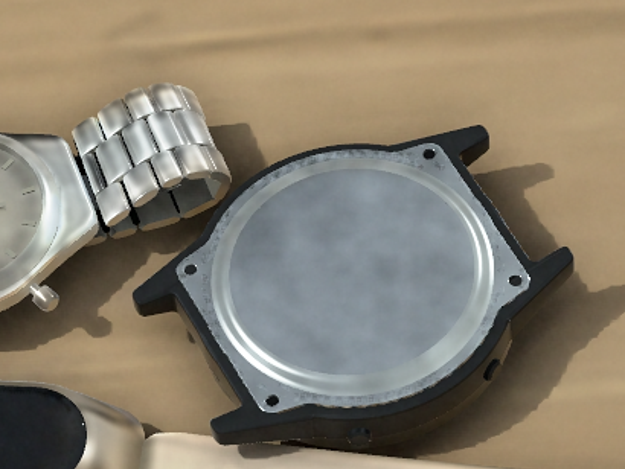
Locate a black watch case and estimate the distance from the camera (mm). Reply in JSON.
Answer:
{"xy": [394, 344], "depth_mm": 571}

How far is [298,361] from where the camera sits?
0.57 m

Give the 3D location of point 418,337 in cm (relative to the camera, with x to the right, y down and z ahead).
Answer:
(1.5, 1.5, 57.2)

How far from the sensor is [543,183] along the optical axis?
601 millimetres

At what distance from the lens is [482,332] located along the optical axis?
0.57 metres

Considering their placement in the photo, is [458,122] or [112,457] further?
[458,122]

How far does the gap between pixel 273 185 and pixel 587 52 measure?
2.31 inches

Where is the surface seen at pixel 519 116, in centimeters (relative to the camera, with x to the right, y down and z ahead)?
(3.2, -1.8, 60.9)

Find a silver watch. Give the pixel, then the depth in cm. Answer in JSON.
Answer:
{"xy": [26, 203], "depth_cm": 59.1}

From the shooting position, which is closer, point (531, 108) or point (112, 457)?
point (112, 457)

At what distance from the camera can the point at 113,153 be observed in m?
0.60

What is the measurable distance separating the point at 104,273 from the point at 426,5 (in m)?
0.07

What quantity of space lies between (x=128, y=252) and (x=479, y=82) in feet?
0.20

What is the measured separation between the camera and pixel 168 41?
0.62 meters

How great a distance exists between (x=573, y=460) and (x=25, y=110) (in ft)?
0.35

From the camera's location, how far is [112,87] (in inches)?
24.31

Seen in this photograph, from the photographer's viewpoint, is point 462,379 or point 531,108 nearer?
point 462,379

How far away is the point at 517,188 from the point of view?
23.67 inches

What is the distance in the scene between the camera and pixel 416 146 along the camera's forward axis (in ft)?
1.94
